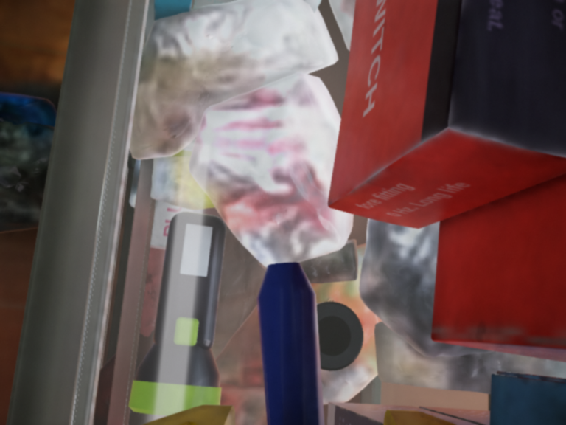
What is the distance between the camera and the blue rod seen at (291,371)? Tell me briefly. -> Close to 10.1 cm.
What is the distance between the camera and point (558,259)? Tell me briefly. -> Close to 8.4 cm.
What is the distance between the camera and point (57,60)? Tell me briefly. -> Close to 94.0 cm.
What is the distance between the camera and point (30,300)? Tell me briefly. -> Close to 10.8 cm.
What is the distance between the camera and point (10,85)? Tell me briefly. -> Close to 91.6 cm.
What is the distance between the camera and point (370,50)? Tell me briefly. -> Close to 11.1 cm.
Estimate, in the real 3D scene, the distance from the blue rod seen at (291,371) to point (30,300). Answer in a sentence. -> My estimate is 4.9 cm.
